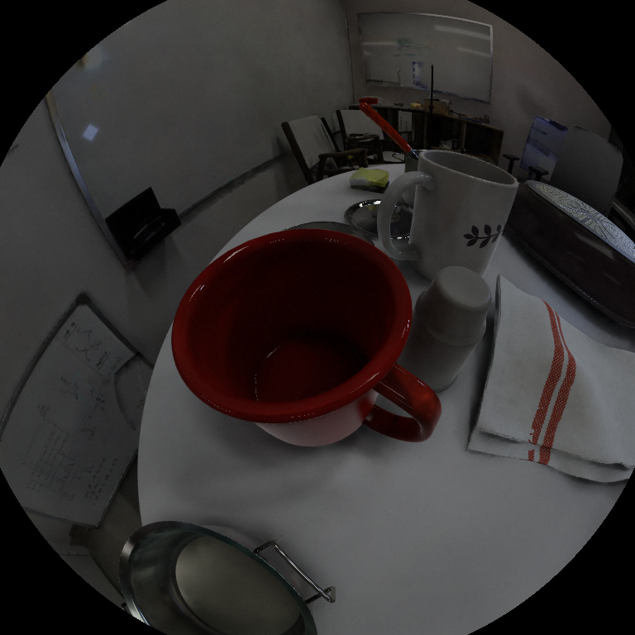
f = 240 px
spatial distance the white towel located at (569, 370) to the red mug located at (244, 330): 21.3 cm
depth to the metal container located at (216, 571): 7.2 cm
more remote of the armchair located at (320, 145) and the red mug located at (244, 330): the armchair
